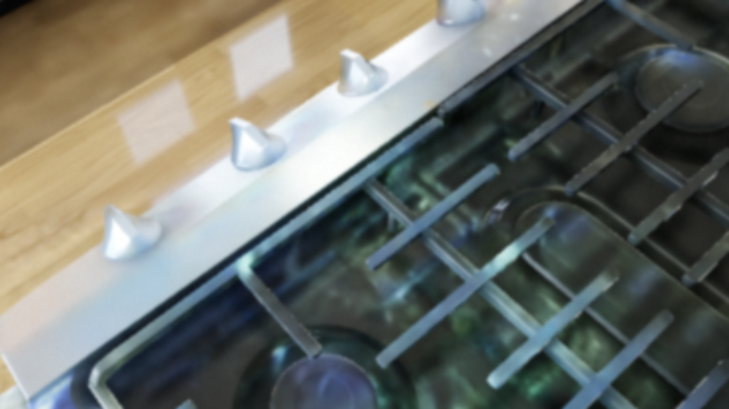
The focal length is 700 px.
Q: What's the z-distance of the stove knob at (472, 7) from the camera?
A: The distance from the camera to the stove knob at (472, 7) is 26.0 inches.
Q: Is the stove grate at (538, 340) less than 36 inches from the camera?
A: Yes
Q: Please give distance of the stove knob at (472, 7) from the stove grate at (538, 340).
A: Straight-line distance, the stove knob at (472, 7) to the stove grate at (538, 340): 13.2 inches.
